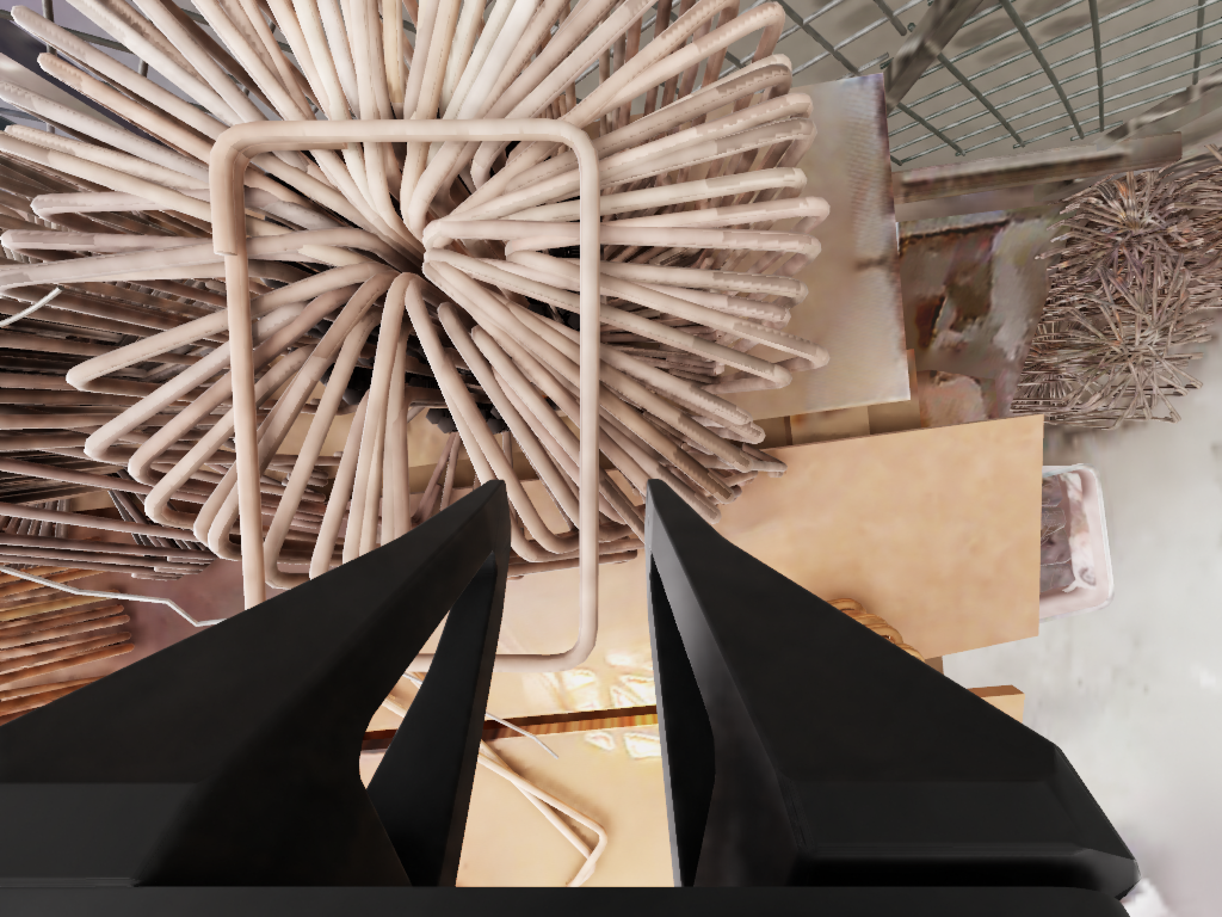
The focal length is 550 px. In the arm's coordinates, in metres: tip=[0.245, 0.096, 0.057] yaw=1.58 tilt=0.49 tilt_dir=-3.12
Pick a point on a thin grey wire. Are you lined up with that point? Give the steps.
Thin grey wire: pixel (28, 574)
Going straight down, the gripper lands at: (586, 481)
Error right in the picture ~ -0.217 m
Error up in the picture ~ -0.045 m
Picture right, in the arm's axes = (cos(yaw), sin(yaw)) = (cos(1.58), sin(1.58)) = (-0.009, 1.000)
Picture up, in the arm's axes = (-sin(yaw), cos(yaw)) = (-1.000, -0.009)
Move = error right * picture right + error up * picture up = -0.217 * (-0.009, 1.000) + (-0.045) * (-1.000, -0.009) = (0.047, -0.217) m
Goal = tip + move = (0.245, 0.096) + (0.047, -0.217) = (0.292, -0.121) m
Length of the move = sqrt(0.047**2 + (-0.217)**2) = 0.222 m
Lined up (within 0.02 m)? 0.222 >= 0.02, so no
